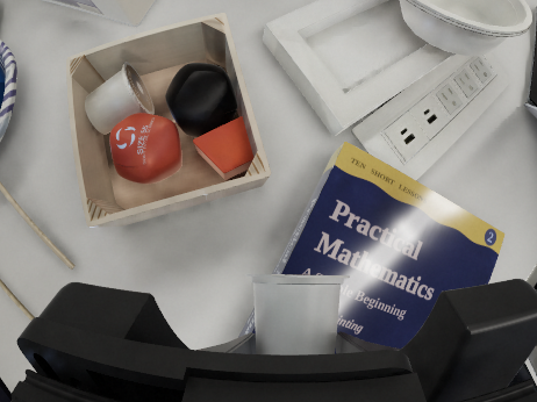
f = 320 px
**Question:** How far do the fingertips need to slide left or right to match up with the white bowl at x=463, y=0? No need to be exact. Tell me briefly.
**Answer:** About 20 cm to the right.

**Question:** How far do the fingertips need to slide left or right to match up with the white tray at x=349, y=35? No need to be exact. Tell me briefly.
**Answer:** About 6 cm to the right.

**Question:** How far ahead, along the approach direction, is the white tray from the gripper fingers? No need to be exact. Answer in a sentence.
**Answer:** That'd be 22 cm.

**Question:** Would the hand remain short of the white bowl at x=463, y=0 following a 33 cm forward move along its axis? (Y/N)
**Answer:** N

